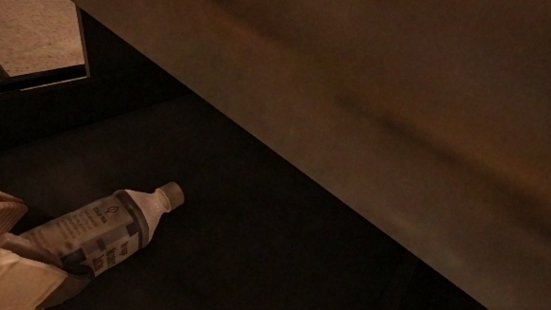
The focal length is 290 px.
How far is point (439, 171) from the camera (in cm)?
14.1
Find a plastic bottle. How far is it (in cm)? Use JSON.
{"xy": [129, 225], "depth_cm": 28.2}
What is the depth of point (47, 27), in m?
1.157
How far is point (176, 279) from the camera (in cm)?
32.1
